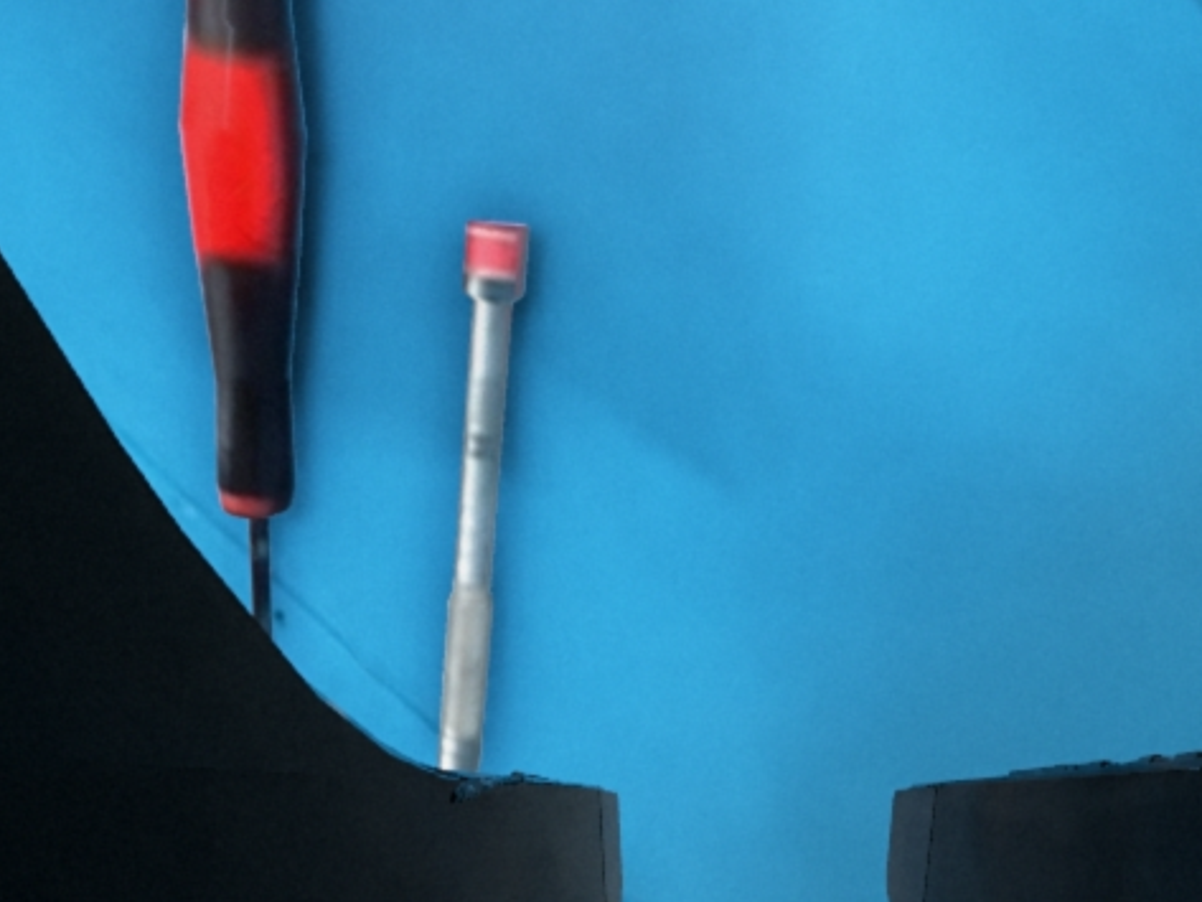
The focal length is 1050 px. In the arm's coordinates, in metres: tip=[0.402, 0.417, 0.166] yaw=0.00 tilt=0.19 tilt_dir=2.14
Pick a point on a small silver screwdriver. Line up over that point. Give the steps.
Small silver screwdriver: pixel (484, 242)
Where the gripper would land: (781, 530)
Gap right in the image ≈ -0.043 m
Gap up in the image ≈ 0.045 m
Image right, in the arm's axes = (cos(yaw), sin(yaw)) = (cos(0.00), sin(0.00)) = (1.000, 0.000)
Image up, in the arm's axes = (-sin(yaw), cos(yaw)) = (0.000, 1.000)
Move = gap right · image right + gap up · image up = -0.043 · (1.000, 0.000) + 0.045 · (0.000, 1.000) = (-0.043, 0.045) m
Goal = tip + move = (0.402, 0.417) + (-0.043, 0.045) = (0.359, 0.462) m
Length of the move = √((-0.043)² + 0.045²) = 0.062 m
Lined up before moving (within 0.02 m)? 0.062 ≥ 0.02, so no
